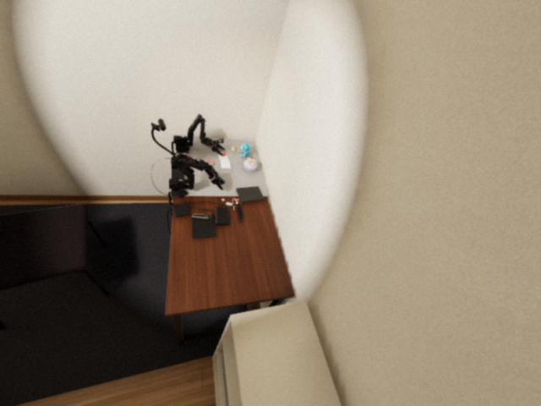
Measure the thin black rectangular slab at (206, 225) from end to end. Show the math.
True size: about 11.5 cm
Edges: (192, 226), (215, 225)
Apparent size = sqrt((215 - 192)^2 + (226 - 225)^2) = 23 px
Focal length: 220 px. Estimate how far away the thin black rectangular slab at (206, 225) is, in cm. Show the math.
Depth = focal length * true size / apparent size = 220 * 11.5 / 23 = 110.0 cm
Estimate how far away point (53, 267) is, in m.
1.07
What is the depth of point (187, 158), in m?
1.14
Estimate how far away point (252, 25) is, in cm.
123.5
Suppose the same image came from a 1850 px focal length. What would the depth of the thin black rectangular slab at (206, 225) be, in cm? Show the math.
Depth = focal length * true size / apparent size = 1850 * 11.5 / 23 = 925.0 cm
